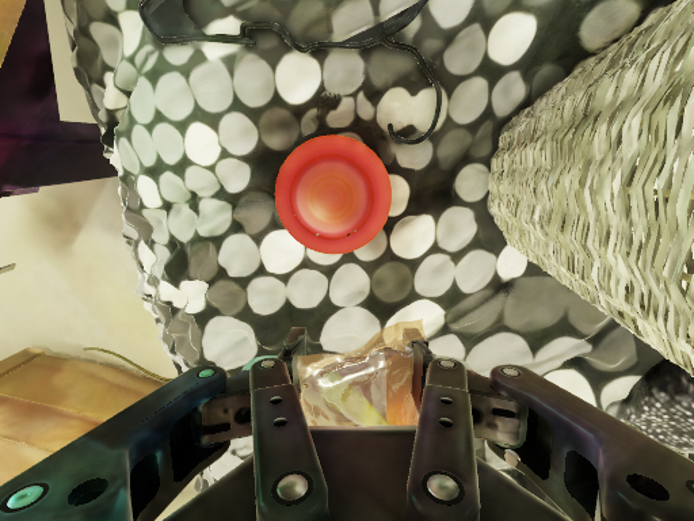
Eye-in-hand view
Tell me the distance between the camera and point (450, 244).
Approx. 14.9 inches.
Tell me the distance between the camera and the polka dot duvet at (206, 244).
Approx. 16.0 inches.
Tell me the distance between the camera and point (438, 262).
Approx. 15.2 inches.
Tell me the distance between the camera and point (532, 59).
Approx. 12.7 inches.
